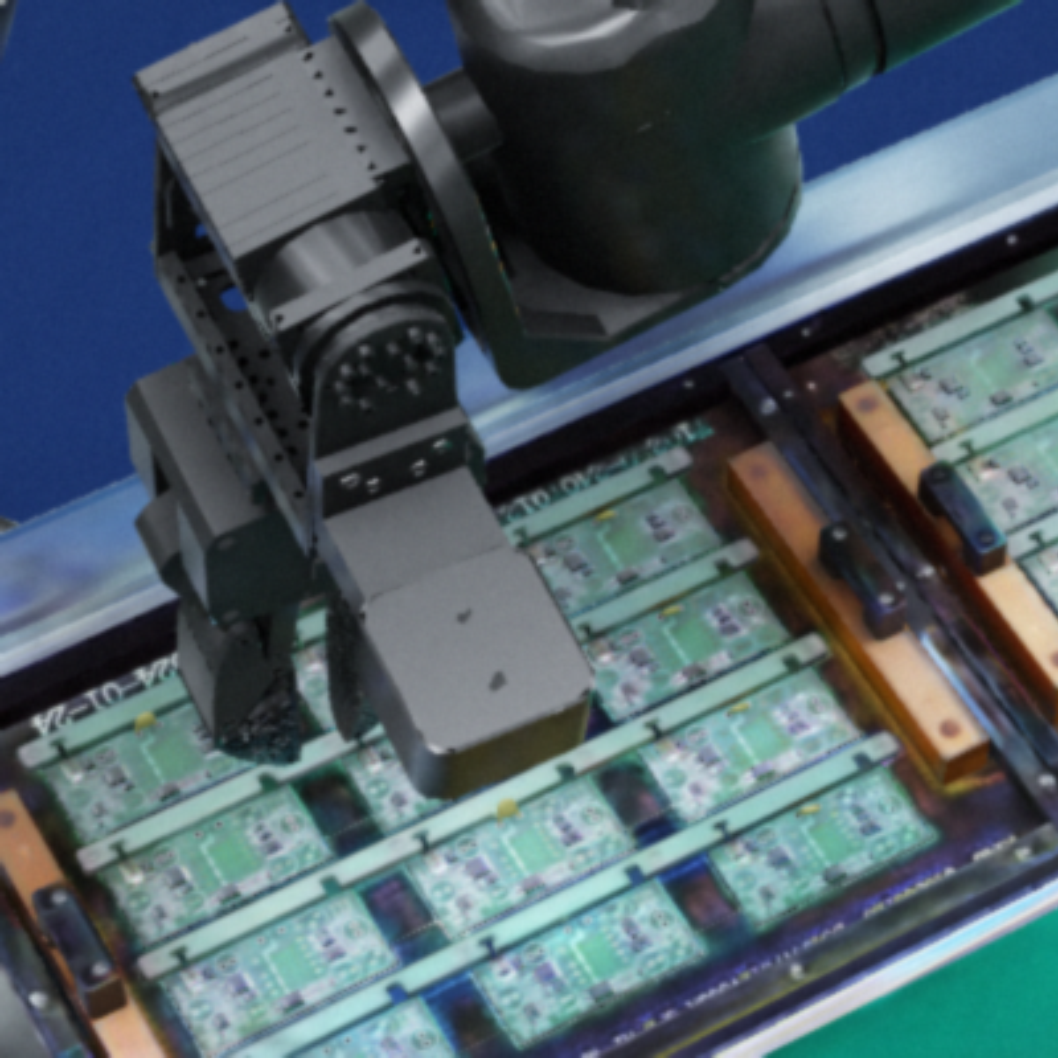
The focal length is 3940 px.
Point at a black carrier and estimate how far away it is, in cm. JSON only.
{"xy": [707, 411], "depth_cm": 137.4}
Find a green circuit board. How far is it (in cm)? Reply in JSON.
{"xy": [564, 961], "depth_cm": 124.4}
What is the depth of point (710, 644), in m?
1.32
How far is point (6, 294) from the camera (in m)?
2.33
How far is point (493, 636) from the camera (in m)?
0.94
